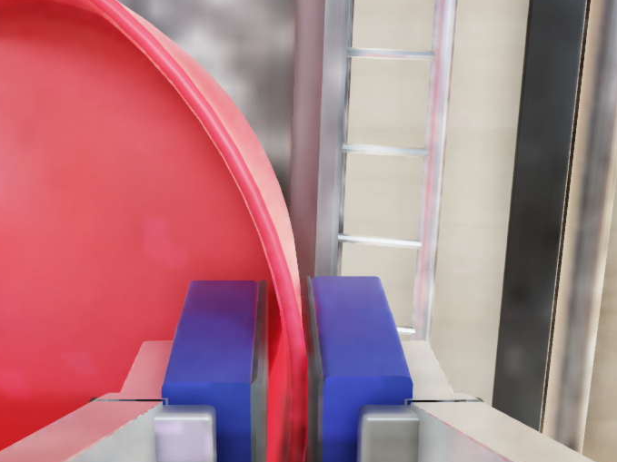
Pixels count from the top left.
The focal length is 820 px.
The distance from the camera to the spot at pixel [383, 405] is 9 cm.
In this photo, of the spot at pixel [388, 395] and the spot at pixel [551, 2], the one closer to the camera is the spot at pixel [388, 395].
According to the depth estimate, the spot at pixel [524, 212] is 23 cm from the camera.
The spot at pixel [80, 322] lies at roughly 15 cm from the camera.
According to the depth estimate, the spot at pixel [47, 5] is 13 cm from the camera.
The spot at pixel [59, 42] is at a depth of 14 cm.
